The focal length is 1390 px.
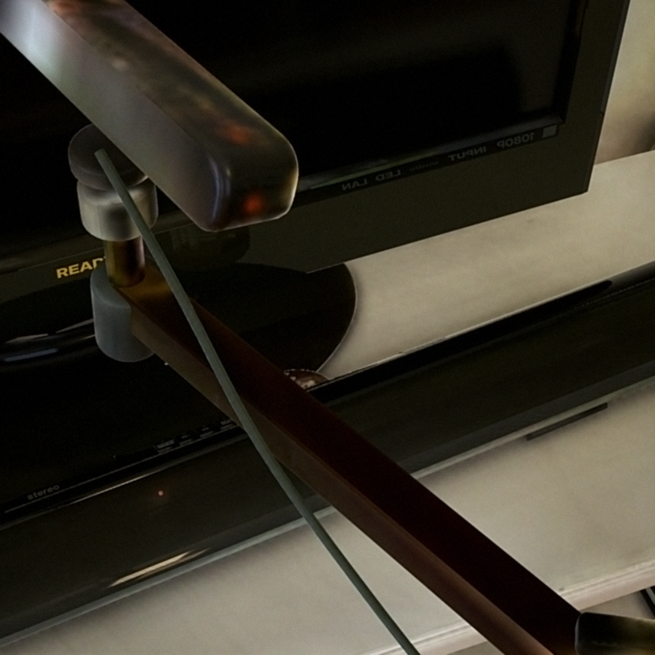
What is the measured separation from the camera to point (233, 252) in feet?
3.038

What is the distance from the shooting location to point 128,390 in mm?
942

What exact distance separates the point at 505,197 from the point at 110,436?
330 mm

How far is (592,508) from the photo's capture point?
890 millimetres

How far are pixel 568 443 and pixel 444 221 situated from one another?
0.184m

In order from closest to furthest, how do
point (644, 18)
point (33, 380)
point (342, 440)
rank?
point (342, 440) → point (33, 380) → point (644, 18)

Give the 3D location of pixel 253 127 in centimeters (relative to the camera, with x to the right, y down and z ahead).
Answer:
(-2.4, -6.3, 43.8)

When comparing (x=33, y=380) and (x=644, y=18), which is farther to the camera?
(x=644, y=18)

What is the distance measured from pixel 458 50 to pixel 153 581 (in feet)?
1.263

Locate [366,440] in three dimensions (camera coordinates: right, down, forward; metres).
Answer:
(0.014, 0.039, 0.485)

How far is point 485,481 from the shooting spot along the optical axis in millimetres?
904

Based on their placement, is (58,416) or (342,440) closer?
(342,440)

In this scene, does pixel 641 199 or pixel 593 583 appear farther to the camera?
pixel 641 199

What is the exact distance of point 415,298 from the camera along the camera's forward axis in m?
1.018

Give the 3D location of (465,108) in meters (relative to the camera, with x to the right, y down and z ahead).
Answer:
(0.093, -0.147, 0.933)

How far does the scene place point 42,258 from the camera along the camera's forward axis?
0.863 metres

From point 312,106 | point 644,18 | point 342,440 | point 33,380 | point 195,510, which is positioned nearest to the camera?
point 342,440

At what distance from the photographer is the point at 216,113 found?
1.447ft

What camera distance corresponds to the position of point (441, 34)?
2.874 feet

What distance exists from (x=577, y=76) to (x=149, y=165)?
1.814 feet

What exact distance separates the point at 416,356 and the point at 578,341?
0.110 m

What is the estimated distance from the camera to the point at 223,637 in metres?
0.823

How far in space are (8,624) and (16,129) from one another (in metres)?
0.281
